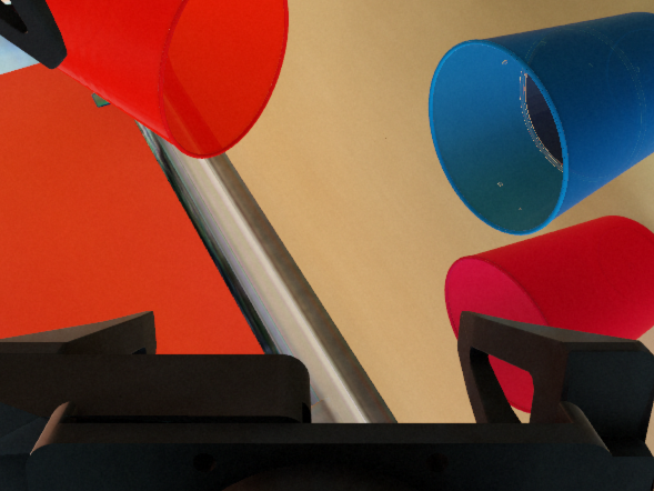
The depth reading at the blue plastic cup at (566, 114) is 0.227 m.
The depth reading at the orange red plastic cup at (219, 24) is 0.285 m.
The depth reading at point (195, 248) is 0.885 m.
